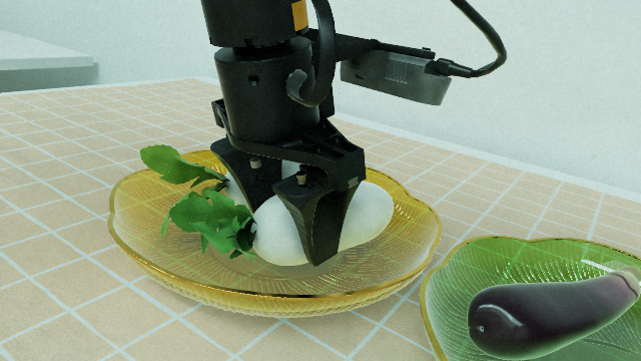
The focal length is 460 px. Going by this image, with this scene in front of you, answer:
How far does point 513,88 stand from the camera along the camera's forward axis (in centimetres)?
66.2

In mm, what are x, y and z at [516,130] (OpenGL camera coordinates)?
(290, 73, -674)

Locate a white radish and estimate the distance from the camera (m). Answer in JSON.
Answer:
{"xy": [258, 235], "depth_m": 0.304}

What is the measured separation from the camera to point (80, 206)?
392mm

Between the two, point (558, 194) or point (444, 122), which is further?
point (444, 122)

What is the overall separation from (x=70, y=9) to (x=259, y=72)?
1259 millimetres

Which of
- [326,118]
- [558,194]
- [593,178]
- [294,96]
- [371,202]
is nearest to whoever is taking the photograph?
[294,96]

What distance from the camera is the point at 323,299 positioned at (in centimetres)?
24.8

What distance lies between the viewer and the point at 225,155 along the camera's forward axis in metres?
0.31

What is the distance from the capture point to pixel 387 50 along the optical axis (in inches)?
11.36

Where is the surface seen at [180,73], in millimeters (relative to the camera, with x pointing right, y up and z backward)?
(-324, 248, -1056)

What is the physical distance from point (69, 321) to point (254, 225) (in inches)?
4.78

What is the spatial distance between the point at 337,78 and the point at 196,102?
251 mm

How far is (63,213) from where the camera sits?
0.38m

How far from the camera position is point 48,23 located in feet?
4.34

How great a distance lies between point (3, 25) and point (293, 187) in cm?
166.6

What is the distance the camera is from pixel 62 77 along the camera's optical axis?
135.3 centimetres
